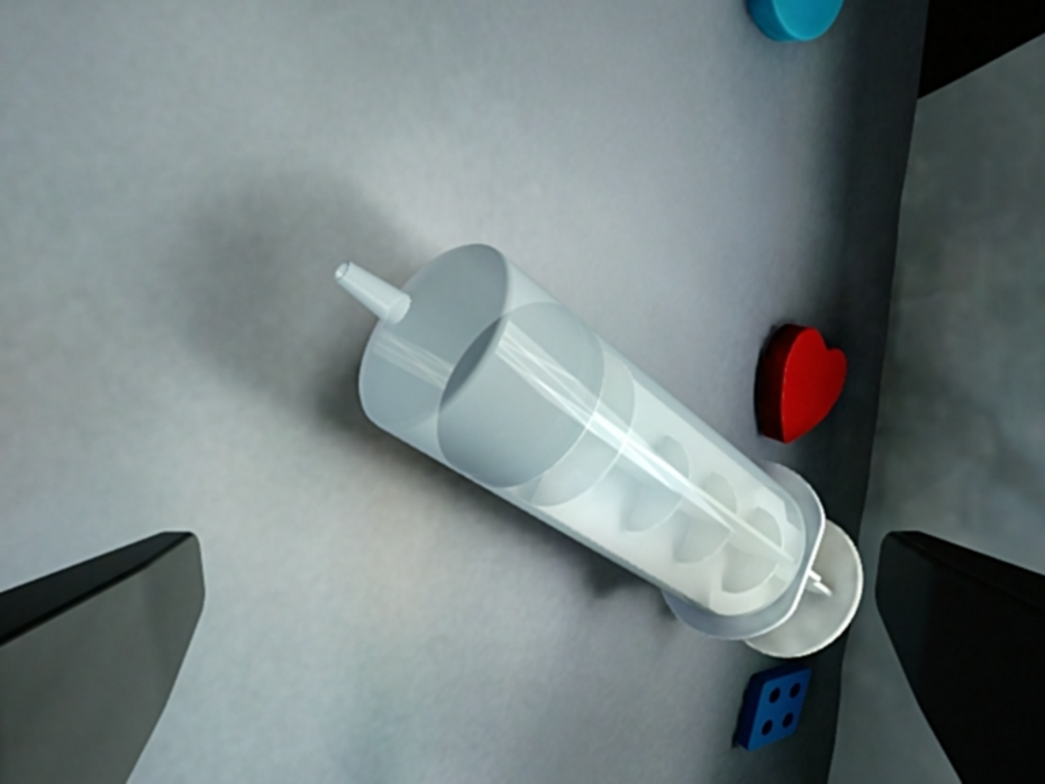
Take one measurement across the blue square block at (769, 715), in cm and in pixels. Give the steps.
Real span: about 4.9 cm
Opposite edges: (761, 745), (783, 664)
Span in the image = sqrt((783 - 761)^2 + (745 - 664)^2) = 84 px
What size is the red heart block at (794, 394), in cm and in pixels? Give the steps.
Real span: about 5.9 cm
Opposite edges: (779, 442), (816, 330)
Span in the image = sqrt((816 - 779)^2 + (442 - 330)^2) = 118 px
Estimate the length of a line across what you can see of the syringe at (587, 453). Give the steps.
Real span: about 6.3 cm
Opposite edges: (543, 521), (641, 370)
Span in the image = sqrt((641 - 543)^2 + (521 - 370)^2) = 180 px
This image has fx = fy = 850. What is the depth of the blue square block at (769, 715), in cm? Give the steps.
Depth = focal length * real span / span in the image = 850 * 4.9 / 84 = 49.6 cm
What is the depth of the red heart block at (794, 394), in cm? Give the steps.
Depth = focal length * real span / span in the image = 850 * 5.9 / 118 = 42.5 cm
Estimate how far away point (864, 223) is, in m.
0.454
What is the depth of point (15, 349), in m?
0.232
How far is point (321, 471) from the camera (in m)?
0.297
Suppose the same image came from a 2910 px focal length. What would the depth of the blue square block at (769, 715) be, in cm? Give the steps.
Depth = focal length * real span / span in the image = 2910 * 4.9 / 84 = 169.8 cm
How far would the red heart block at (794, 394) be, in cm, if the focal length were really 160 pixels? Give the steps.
Depth = focal length * real span / span in the image = 160 * 5.9 / 118 = 8.0 cm
